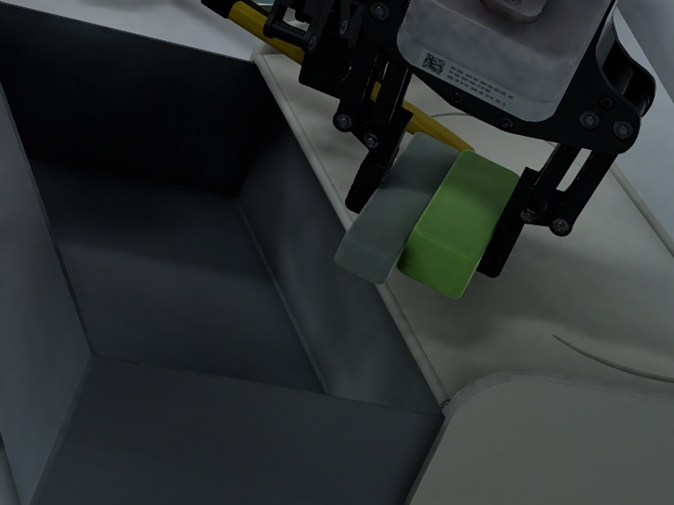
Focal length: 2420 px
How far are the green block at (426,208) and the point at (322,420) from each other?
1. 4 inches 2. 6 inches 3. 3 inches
3.
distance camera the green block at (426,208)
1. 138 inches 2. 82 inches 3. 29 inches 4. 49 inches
3.
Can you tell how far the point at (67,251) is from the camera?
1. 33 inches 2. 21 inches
1.
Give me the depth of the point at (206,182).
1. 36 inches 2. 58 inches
1.
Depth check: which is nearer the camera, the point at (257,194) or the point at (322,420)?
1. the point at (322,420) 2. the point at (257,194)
1.
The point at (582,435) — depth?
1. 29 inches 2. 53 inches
1.
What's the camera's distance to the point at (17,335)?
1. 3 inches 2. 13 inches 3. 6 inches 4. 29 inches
4.
